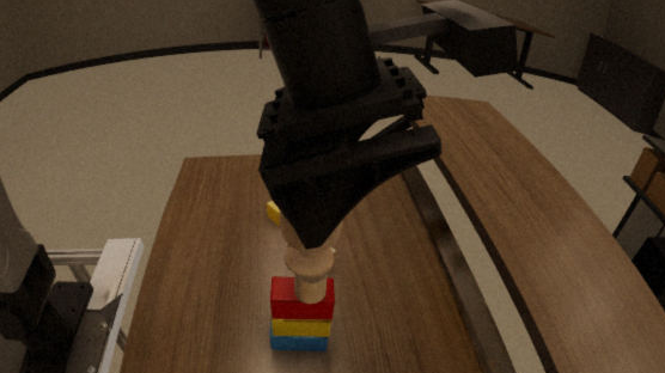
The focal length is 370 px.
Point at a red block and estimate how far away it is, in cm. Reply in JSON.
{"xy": [285, 289], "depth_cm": 34.5}
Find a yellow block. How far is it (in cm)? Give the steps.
Location: (312, 325)
Endpoints: (271, 327), (329, 328)
Size in pixels = sqrt((329 - 271)**2 + (328 - 327)**2) = 58 px
True size ~ 5.9 cm
Distance = focal length * true size / size in pixels = 370 * 5.9 / 58 = 37.6 cm
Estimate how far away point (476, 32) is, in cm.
14.4
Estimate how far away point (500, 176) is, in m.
0.43
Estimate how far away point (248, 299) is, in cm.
44.3
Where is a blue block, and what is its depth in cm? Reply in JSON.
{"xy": [318, 343], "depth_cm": 38.3}
